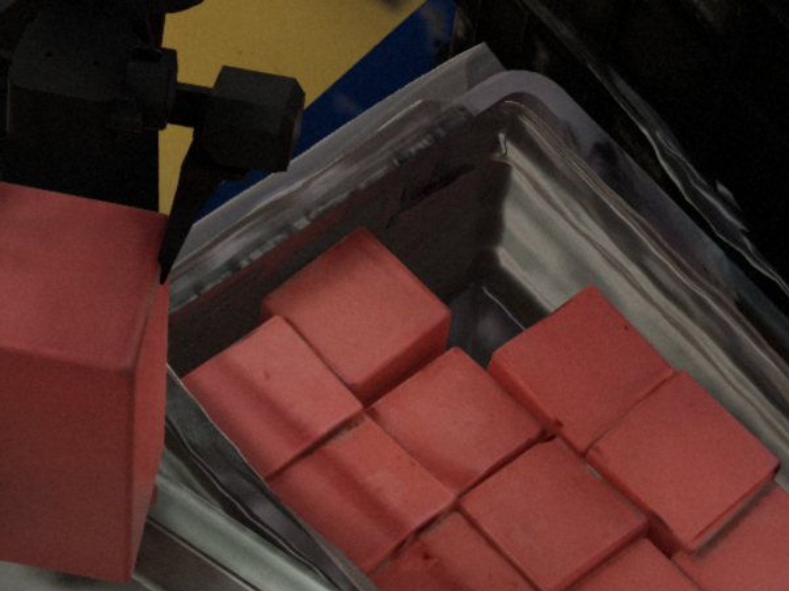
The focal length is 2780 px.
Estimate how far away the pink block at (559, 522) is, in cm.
181.9
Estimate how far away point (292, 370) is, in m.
1.765
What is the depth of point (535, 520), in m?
1.750
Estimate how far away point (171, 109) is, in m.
1.186
